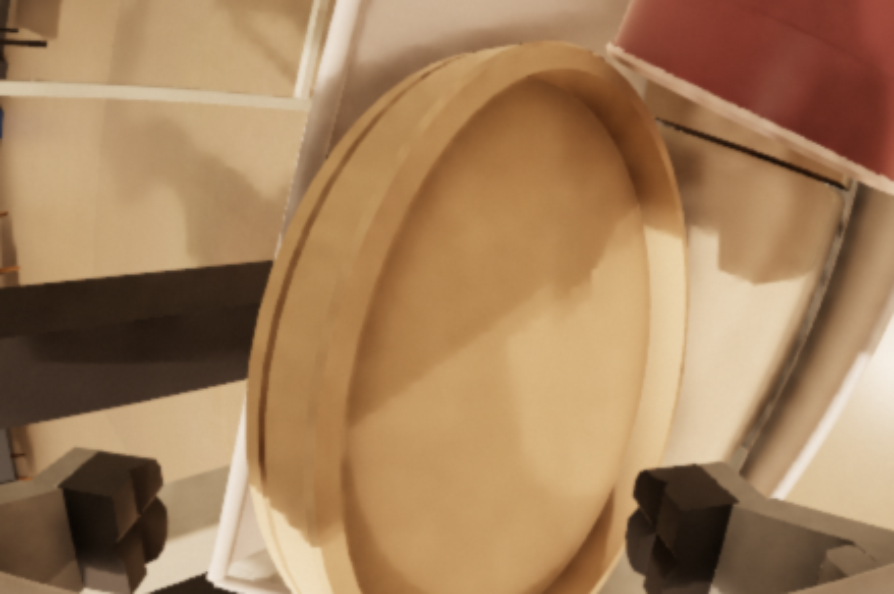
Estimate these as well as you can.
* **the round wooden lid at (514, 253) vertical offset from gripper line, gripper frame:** up: 38 millimeters
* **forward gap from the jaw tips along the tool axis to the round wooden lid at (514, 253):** 40 millimeters
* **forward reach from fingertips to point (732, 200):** 87 millimeters
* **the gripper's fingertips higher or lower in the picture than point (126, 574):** higher
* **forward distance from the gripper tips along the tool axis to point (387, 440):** 15 millimeters
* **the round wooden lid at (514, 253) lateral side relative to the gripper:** right
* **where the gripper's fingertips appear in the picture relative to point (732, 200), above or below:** below
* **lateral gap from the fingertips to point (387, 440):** left: 2 millimeters
